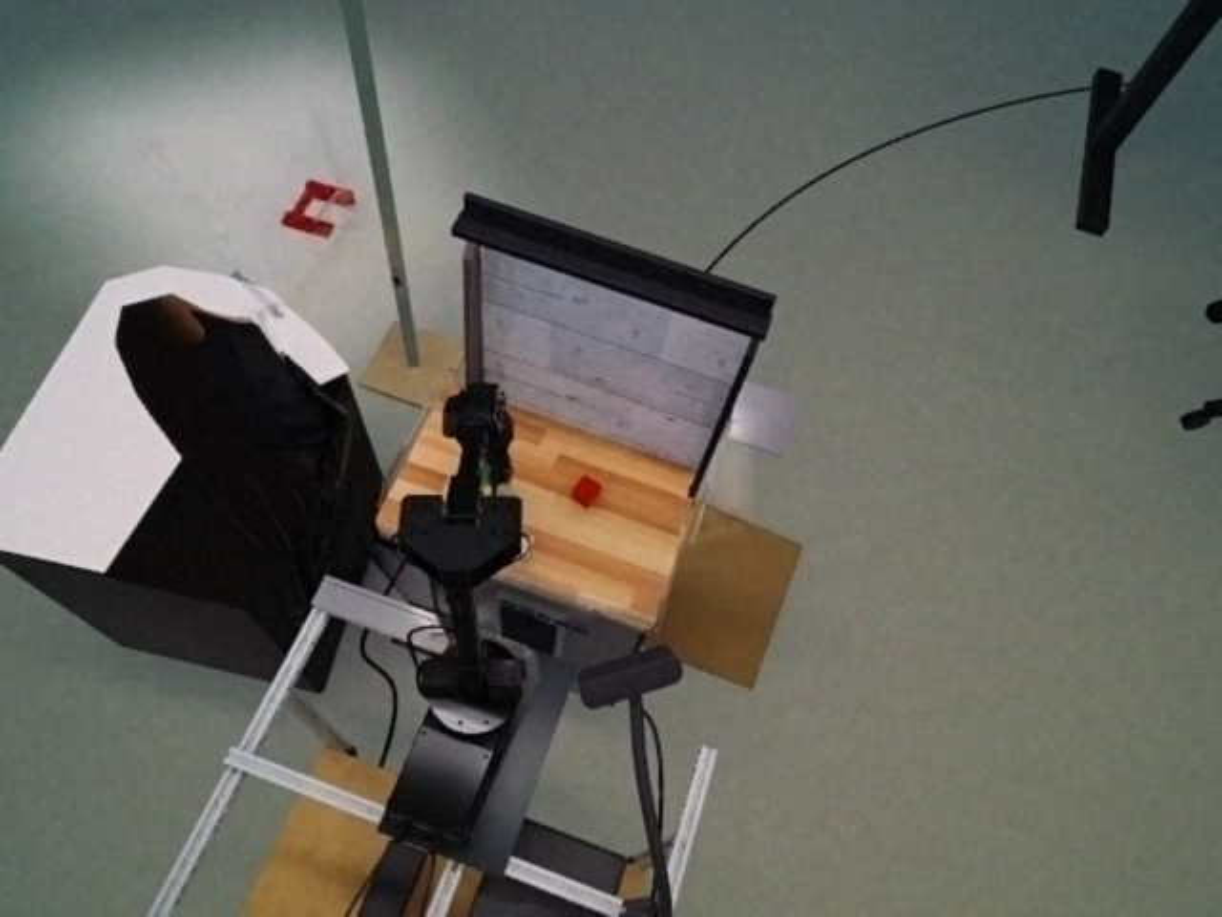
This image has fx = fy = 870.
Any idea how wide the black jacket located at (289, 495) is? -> approximately 21.3 centimeters
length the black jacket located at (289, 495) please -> approximately 45.5 centimeters
